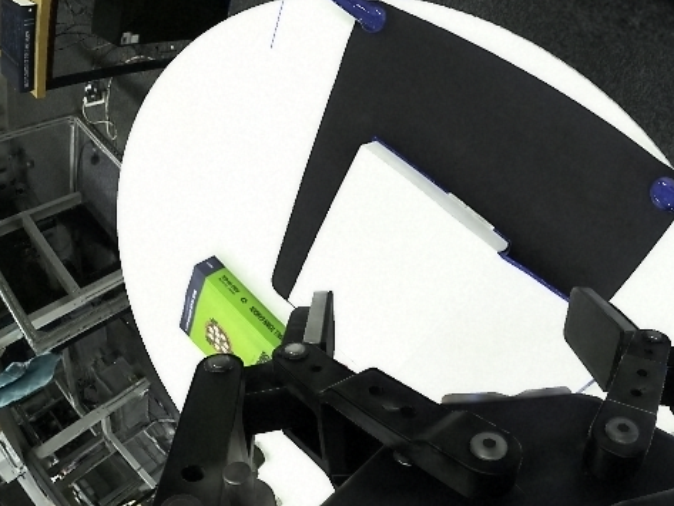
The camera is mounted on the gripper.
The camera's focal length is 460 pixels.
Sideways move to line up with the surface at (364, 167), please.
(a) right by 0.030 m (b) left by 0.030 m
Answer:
b
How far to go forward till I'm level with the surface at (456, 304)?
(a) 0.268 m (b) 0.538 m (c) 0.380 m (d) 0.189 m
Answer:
a
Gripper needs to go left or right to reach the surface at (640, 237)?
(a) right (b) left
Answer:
a
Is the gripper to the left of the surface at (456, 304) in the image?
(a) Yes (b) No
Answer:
a
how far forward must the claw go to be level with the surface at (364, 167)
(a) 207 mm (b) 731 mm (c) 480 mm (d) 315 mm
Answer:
d
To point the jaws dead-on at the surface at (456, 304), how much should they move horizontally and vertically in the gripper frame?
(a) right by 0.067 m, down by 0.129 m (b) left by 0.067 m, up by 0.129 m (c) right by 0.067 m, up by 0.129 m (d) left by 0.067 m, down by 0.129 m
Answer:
a
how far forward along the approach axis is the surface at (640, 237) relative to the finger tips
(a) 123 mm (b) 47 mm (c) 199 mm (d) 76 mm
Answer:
c
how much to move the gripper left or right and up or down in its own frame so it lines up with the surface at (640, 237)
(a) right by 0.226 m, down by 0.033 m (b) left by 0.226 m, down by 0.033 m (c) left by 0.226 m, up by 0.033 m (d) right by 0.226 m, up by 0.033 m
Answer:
a
